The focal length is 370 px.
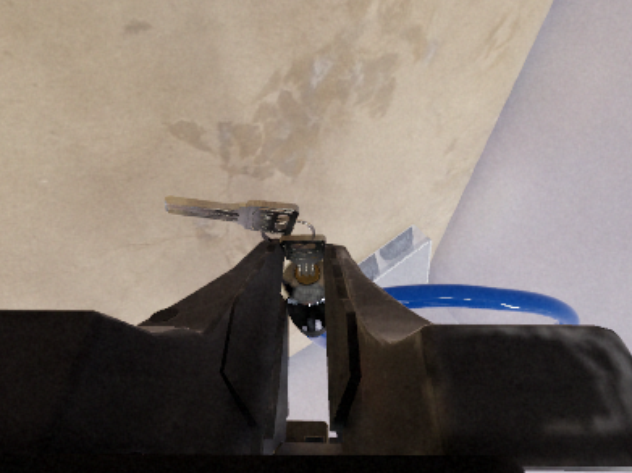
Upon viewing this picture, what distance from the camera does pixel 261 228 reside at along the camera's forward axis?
0.436ft

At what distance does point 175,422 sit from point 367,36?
23.8 centimetres

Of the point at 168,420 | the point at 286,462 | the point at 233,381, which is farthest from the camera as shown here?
the point at 233,381

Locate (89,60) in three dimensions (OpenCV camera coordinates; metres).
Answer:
(-0.097, -0.077, 0.159)

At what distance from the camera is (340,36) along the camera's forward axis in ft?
0.72

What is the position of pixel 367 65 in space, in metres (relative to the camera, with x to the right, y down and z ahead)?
(0.036, -0.118, 0.248)

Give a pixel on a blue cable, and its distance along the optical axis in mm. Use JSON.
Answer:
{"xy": [511, 296], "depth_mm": 197}

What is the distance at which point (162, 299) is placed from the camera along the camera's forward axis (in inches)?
12.93

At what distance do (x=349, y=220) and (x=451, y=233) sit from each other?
302 mm

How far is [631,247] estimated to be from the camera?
0.37 meters

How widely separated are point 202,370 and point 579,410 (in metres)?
0.06

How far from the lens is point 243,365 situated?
95 millimetres

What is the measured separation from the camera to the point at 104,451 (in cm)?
4.0

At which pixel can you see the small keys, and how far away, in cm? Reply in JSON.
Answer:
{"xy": [264, 217], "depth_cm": 12.6}

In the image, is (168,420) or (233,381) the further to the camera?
(233,381)

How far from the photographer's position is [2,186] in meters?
0.18

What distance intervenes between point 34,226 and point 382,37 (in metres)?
0.23

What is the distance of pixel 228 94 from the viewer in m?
0.21
